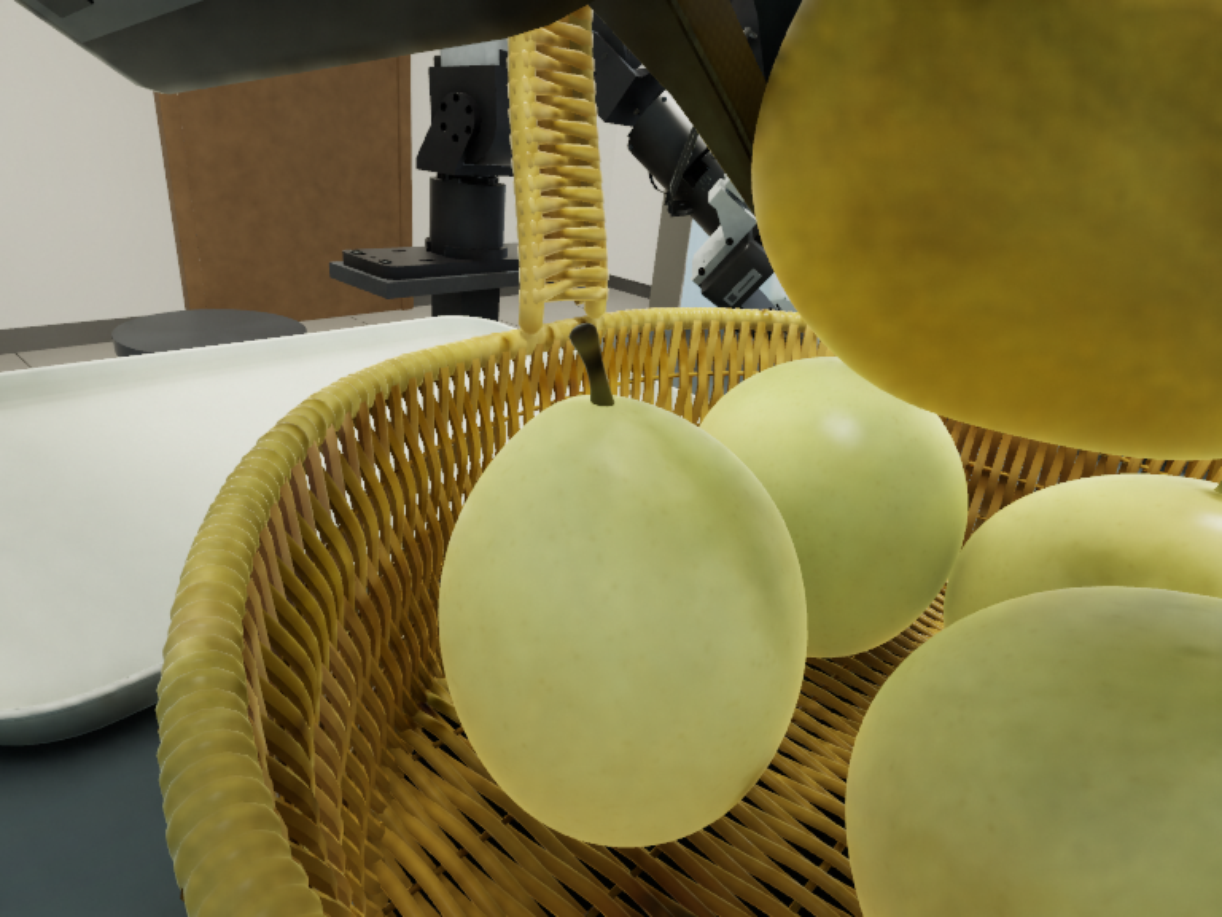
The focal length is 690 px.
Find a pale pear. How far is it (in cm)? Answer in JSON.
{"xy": [557, 664], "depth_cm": 10.1}
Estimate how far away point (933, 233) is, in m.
0.07
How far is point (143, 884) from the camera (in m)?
0.13
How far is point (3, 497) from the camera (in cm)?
22.7
